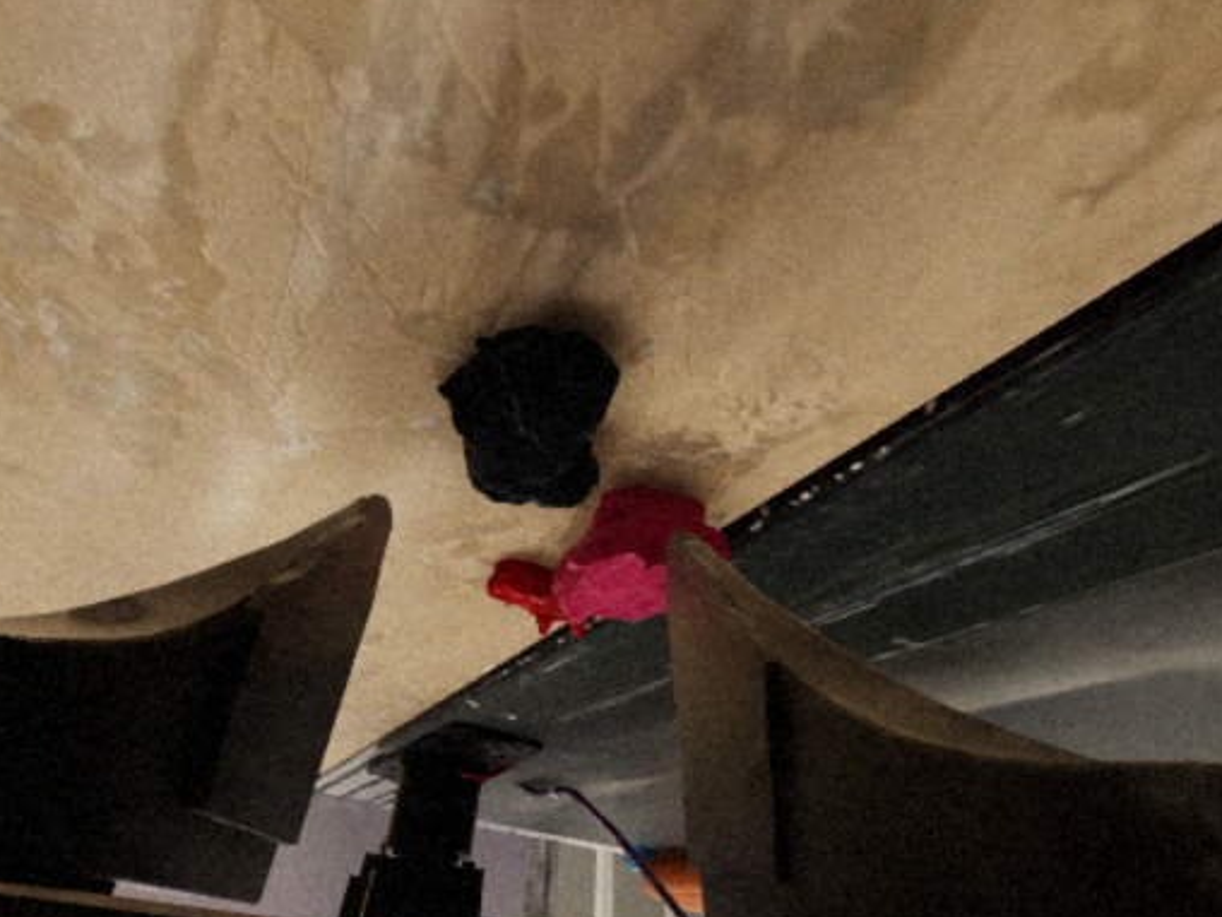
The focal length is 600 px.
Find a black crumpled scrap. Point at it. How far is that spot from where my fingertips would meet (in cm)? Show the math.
Where the fingertips would meet: pixel (527, 507), depth ≈ 14.1 cm
Black crumpled scrap: pixel (506, 412), depth ≈ 14.7 cm
Forward = object depth - fingertip depth = 14.7 - 14.1 = 0.6 cm
Right of the fingertips ≈ -0.5 cm
Down from the fingertips ≈ -2.2 cm
Total distance = sqrt(forward^2 + right^2 + down^2) = sqrt(0.6^2 + (-0.5)^2 + (-2.2)^2) = 2.3 cm
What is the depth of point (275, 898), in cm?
60.7
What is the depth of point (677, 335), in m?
0.147
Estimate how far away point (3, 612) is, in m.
0.338
